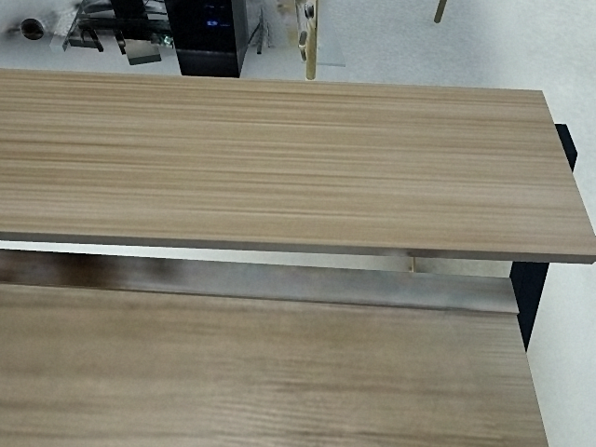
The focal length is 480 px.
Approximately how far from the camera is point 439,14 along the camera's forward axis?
5.750 feet
